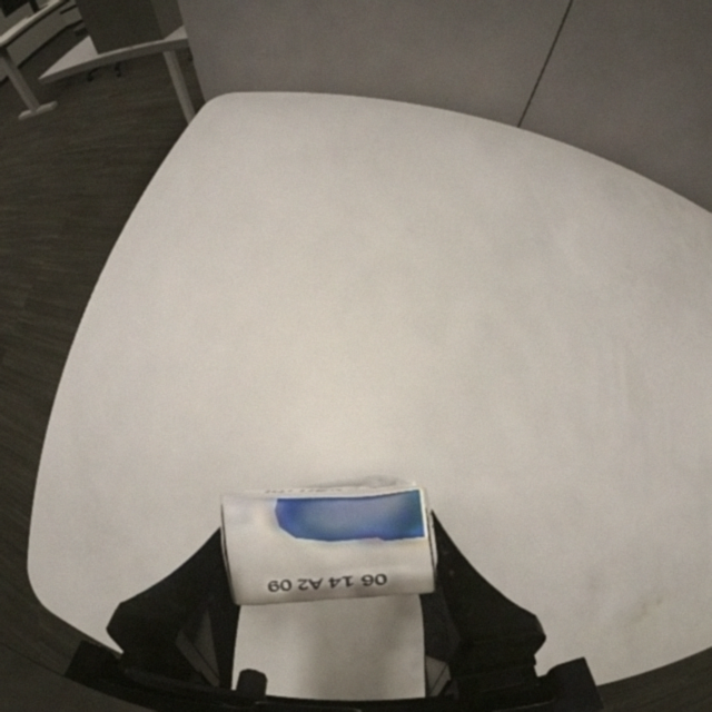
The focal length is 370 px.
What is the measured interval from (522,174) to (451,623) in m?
0.395

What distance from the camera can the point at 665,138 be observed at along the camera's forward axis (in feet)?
0.937

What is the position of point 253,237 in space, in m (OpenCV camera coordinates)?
(-0.087, -0.100, 0.295)

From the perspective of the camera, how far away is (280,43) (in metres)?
0.305

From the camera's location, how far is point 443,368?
0.260 metres

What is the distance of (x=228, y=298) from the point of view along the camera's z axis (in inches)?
10.84

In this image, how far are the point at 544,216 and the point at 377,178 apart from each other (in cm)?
16.7

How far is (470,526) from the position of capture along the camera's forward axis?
0.735ft

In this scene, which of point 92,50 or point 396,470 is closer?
point 396,470

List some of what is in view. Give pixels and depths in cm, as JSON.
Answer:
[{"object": "white drink carton", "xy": [313, 535], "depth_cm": 10.1}]

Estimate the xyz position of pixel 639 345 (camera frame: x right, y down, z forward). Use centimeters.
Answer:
(26.0, -1.0, 27.0)

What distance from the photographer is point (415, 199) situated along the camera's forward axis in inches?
12.25

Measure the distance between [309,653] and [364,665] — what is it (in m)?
0.038

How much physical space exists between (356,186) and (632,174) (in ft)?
1.235

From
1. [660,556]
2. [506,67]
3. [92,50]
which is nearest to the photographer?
[660,556]

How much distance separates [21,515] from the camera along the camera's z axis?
0.835 meters

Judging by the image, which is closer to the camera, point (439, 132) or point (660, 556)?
point (660, 556)

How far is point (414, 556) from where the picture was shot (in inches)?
3.89
